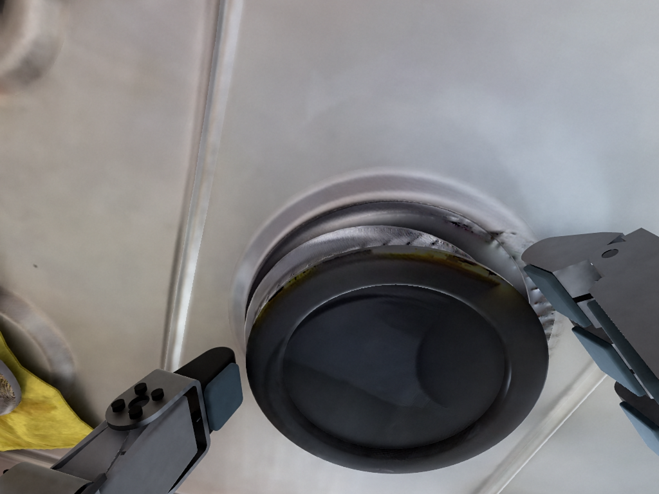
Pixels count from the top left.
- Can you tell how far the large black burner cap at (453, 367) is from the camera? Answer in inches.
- ~5.4in
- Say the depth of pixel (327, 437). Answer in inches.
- ~6.2in
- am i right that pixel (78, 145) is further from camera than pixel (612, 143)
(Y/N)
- Y
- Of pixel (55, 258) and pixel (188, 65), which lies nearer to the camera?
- pixel (188, 65)
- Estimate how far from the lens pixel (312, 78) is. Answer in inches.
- ~5.1in
